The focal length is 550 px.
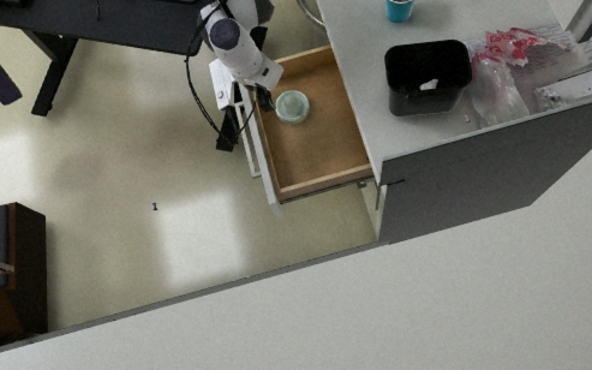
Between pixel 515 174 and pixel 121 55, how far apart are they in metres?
1.833

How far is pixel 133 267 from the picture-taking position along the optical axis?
7.416ft

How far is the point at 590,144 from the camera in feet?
5.034

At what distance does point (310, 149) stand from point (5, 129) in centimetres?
167.0

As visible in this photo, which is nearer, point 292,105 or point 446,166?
point 446,166

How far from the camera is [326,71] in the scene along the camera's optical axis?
1.652m

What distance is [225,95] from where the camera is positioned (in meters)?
1.327

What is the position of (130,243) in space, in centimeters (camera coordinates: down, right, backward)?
(23.8, -68.2, -229.2)

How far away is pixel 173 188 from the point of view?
7.693ft

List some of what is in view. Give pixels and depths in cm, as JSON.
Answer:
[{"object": "black bin", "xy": [419, 71], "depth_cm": 139.1}]

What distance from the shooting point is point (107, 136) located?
2.451 m

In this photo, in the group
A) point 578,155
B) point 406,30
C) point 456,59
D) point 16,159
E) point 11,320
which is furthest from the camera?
point 16,159

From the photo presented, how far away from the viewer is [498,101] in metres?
1.296

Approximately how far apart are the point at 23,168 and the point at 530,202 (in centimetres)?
212.3

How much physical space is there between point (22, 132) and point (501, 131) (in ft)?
6.991

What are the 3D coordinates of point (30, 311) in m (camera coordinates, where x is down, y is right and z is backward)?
(0.467, -0.982, -2.074)

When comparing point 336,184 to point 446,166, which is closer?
point 446,166

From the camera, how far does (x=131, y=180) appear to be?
237.5 cm
